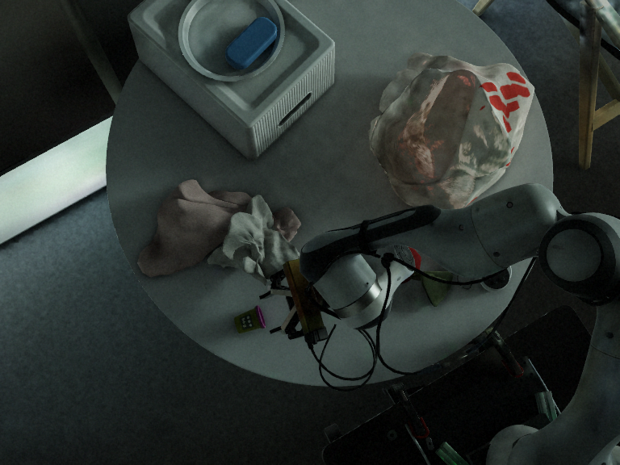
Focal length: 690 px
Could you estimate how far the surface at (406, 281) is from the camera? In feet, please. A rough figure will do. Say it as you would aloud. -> five feet
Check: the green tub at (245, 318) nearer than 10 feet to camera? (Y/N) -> Y
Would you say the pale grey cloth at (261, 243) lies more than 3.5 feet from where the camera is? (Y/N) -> Y
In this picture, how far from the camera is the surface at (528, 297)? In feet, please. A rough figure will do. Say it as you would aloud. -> seven feet
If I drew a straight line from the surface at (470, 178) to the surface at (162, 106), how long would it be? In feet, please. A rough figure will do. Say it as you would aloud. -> two feet
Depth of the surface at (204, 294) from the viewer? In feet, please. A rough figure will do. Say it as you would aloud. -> five feet
